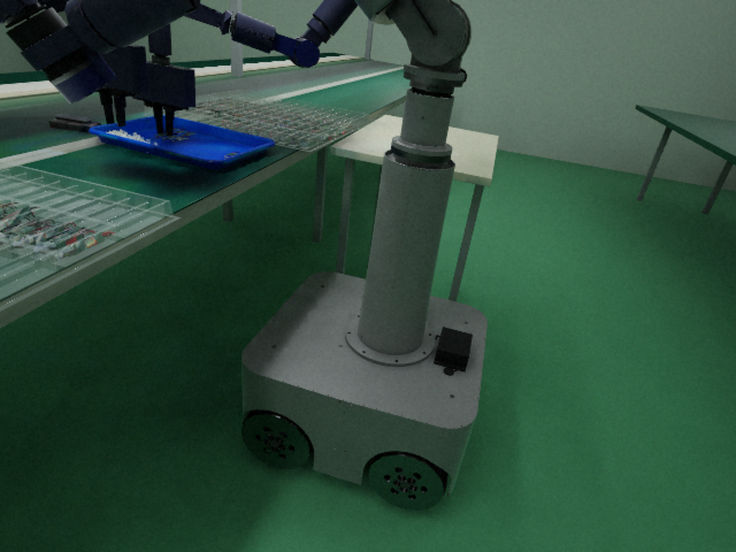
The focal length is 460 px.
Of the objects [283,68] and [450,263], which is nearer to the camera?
[450,263]

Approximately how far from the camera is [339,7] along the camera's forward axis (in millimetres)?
1190

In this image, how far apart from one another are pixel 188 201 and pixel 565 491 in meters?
1.21

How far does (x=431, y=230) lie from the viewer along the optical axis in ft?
3.38

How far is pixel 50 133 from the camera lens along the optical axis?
1079mm

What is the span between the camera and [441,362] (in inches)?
46.50

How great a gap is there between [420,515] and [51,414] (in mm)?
1045

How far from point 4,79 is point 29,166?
34.82 inches

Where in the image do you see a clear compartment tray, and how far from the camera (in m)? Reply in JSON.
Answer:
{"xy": [27, 270], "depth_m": 0.530}

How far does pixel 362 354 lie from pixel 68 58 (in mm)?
822

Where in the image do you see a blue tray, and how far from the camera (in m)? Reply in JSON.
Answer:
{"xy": [200, 146], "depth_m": 1.106}

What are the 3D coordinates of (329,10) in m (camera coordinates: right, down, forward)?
(-0.097, -0.684, 1.189)

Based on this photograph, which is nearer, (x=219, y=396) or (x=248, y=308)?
(x=219, y=396)

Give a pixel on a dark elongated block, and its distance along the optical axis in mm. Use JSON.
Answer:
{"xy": [82, 123], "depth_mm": 1116}

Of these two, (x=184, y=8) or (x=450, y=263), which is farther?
(x=450, y=263)

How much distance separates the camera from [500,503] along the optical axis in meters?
1.20

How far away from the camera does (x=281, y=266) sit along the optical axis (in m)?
2.19

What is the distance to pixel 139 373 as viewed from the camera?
58.55 inches

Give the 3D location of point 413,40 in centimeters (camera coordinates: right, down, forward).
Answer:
(8.6, -43.8, 84.9)

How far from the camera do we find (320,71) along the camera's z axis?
2.82m
